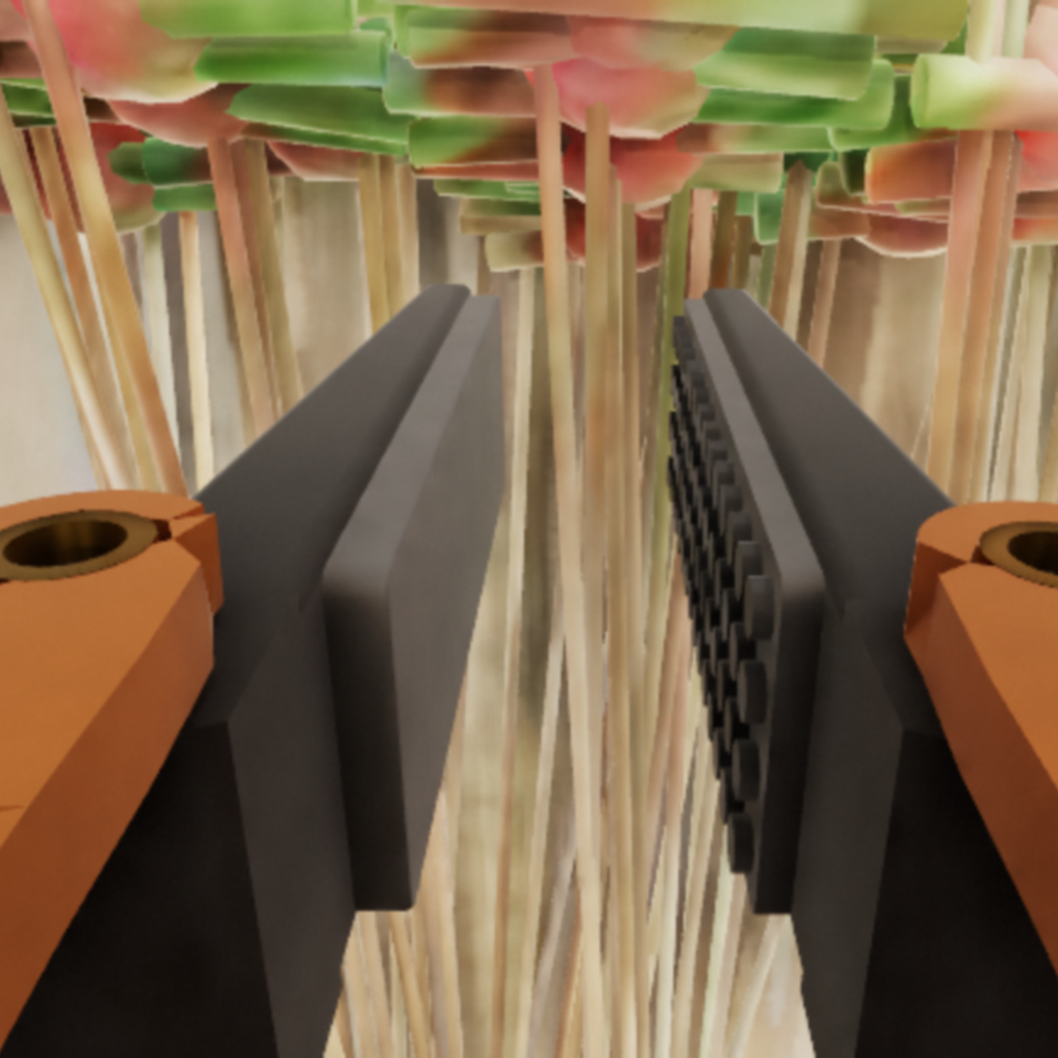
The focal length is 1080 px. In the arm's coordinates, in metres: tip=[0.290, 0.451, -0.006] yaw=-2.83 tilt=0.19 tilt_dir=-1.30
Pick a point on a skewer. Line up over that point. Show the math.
Skewer: at (101, 437)
Where the gripper would land: (586, 382)
Gap right in the image ≈ -0.058 m
Gap up in the image ≈ -0.007 m
Image right, in the arm's axes = (cos(yaw), sin(yaw)) = (cos(-2.83), sin(-2.83)) = (-0.952, -0.307)
Image up, in the arm's axes = (-sin(yaw), cos(yaw)) = (0.307, -0.952)
Move = gap right × image right + gap up × image up = -0.058 × (-0.952, -0.307) + (-0.007) × (0.307, -0.952) = (0.053, 0.024) m
Target = tip + move = (0.290, 0.451) + (0.053, 0.024) = (0.343, 0.475) m
Length of the move = √(0.053² + 0.024²) = 0.058 m
Lined up before the move (within 0.02 m)? 0.058 ≥ 0.02, so no
